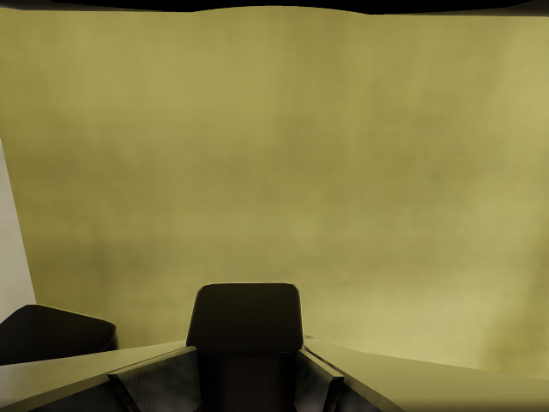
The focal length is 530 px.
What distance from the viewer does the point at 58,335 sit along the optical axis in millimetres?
78

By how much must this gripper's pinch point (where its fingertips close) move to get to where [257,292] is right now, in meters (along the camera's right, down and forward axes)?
(0.001, -0.017, -0.015)

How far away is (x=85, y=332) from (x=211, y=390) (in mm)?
21

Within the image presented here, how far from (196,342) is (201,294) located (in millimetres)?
11

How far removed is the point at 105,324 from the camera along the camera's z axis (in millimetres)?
81

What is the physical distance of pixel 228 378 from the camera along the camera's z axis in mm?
77

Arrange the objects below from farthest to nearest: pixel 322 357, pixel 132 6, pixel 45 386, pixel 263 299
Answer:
1. pixel 263 299
2. pixel 322 357
3. pixel 45 386
4. pixel 132 6

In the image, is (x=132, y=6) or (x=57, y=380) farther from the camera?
(x=57, y=380)

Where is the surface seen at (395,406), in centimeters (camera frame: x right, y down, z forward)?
(0.7, 1.2, 3.1)

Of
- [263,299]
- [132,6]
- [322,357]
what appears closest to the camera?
[132,6]

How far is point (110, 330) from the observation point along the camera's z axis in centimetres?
8.0

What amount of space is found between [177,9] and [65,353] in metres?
0.069

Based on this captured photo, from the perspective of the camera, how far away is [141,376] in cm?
5.0

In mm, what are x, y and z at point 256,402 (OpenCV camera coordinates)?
(-3, 29, 79)

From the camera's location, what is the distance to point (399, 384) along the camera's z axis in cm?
4.0

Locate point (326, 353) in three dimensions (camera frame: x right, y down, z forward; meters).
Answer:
(0.007, 0.020, 0.071)

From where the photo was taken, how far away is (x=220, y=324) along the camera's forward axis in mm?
80

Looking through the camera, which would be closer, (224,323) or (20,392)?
(20,392)

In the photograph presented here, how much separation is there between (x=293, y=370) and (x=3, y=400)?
0.050 m

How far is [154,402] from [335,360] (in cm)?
2.0

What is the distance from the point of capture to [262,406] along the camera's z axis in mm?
80

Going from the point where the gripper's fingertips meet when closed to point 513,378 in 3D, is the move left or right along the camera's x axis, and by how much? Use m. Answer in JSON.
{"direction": "right", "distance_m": 0.024}

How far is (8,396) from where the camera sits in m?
0.034

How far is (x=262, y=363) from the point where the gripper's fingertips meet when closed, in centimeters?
2.9
